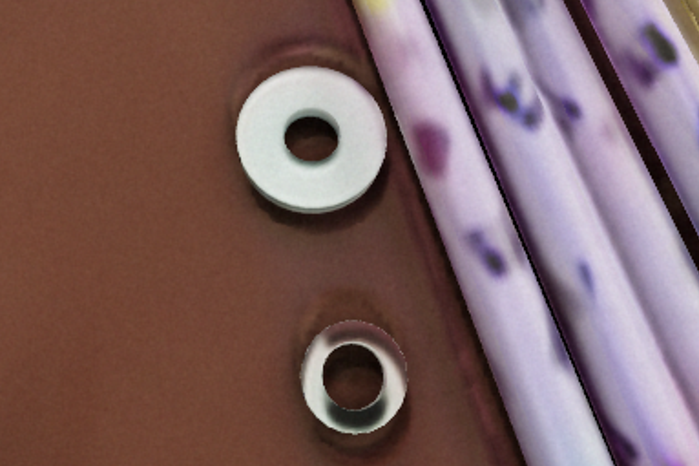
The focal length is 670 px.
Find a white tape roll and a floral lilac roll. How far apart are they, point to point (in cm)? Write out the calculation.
White tape roll: pixel (351, 165), depth: about 28.7 cm
Floral lilac roll: pixel (391, 13), depth: about 29.8 cm
Difference across the image: about 6.9 cm
Depth difference = 29.8 - 28.7 = 1.1 cm
Total distance = sqrt(difference across the image^2 + depth difference^2) = sqrt(6.9^2 + 1.1^2) = 7.0 cm
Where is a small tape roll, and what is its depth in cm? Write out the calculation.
Pixel: (375, 415)
Opposite edges: (354, 319), (354, 432)
Size in pixels = 432 - 319 = 113 px
True size: about 4.1 cm
Distance = focal length * true size / size in pixels = 670 * 4.1 / 113 = 24.3 cm
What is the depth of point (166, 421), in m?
0.258
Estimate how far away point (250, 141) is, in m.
0.290
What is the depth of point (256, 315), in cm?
27.4
